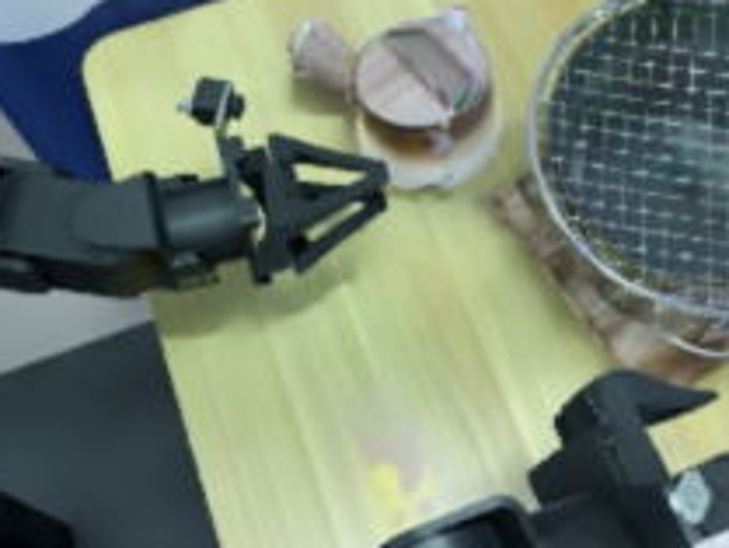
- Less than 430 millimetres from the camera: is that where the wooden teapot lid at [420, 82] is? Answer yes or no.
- no
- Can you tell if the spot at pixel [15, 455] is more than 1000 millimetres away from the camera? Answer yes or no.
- yes
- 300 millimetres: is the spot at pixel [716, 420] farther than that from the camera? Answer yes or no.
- yes
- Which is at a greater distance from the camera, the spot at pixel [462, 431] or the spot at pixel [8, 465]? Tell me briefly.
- The spot at pixel [8, 465] is further.
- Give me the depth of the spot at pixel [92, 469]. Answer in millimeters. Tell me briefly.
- About 1254 millimetres from the camera.
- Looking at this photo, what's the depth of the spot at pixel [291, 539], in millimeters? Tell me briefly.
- 738 millimetres from the camera.
